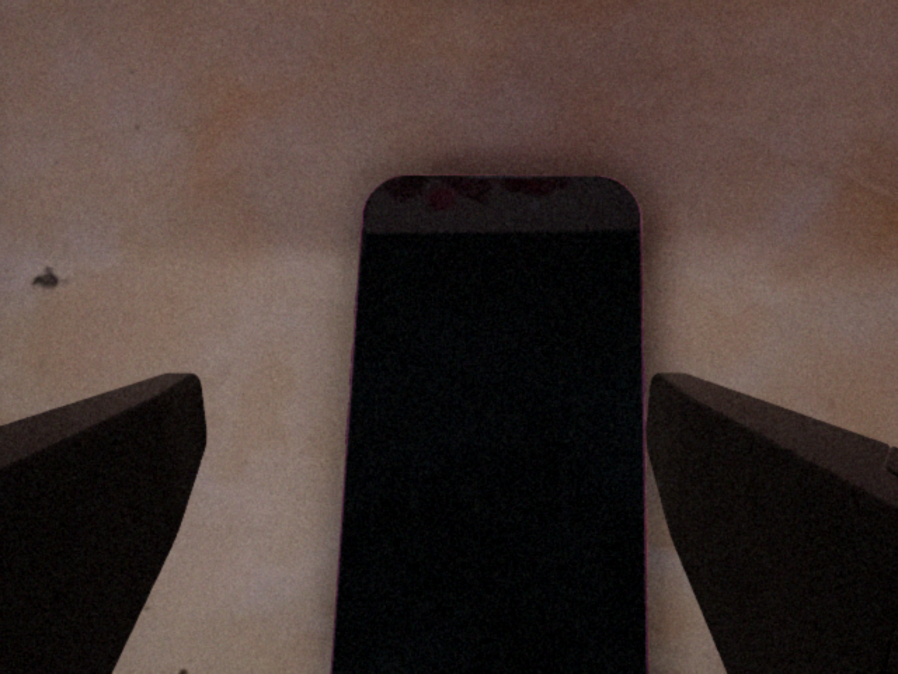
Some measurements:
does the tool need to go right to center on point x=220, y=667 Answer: no
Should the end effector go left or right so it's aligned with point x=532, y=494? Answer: right
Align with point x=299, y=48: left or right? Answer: left
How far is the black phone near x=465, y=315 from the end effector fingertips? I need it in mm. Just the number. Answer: 89
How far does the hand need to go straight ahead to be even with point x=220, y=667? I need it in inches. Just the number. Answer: 2.6
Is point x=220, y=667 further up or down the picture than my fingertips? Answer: down
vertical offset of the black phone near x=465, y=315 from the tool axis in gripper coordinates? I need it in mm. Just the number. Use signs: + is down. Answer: 15
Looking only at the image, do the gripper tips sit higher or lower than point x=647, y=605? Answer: higher
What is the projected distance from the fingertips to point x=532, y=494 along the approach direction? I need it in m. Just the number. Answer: 0.063
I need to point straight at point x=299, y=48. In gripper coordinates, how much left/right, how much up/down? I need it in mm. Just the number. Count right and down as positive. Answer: (-43, -47)
